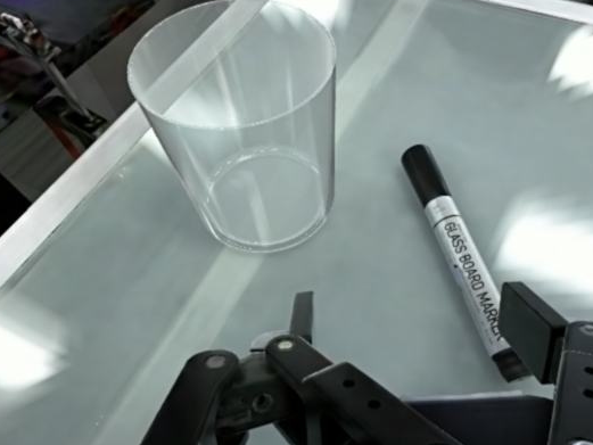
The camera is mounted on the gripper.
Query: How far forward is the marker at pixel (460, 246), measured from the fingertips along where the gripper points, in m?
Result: Approximately 0.039 metres.
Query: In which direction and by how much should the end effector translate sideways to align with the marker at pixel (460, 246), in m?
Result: It comes to 0.035 metres to the right.
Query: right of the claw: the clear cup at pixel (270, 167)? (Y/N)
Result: N.
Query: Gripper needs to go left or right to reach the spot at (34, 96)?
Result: Left, I think.
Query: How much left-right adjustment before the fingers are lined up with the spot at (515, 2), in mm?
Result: Should be 123 millimetres to the right.
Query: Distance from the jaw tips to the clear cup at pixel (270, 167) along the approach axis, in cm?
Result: Still 1.5 centimetres.
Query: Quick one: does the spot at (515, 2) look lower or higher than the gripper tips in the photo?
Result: The spot at (515, 2) is higher in the photo.
